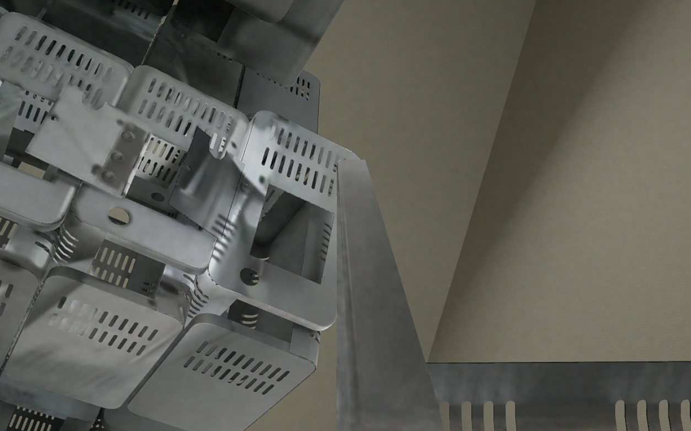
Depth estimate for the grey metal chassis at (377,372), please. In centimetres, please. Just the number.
8
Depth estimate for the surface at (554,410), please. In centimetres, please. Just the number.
26
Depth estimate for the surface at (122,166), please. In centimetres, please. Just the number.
55
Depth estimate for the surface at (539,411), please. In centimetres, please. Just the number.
26
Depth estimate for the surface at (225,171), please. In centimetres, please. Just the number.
59
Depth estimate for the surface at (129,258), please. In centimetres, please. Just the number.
80
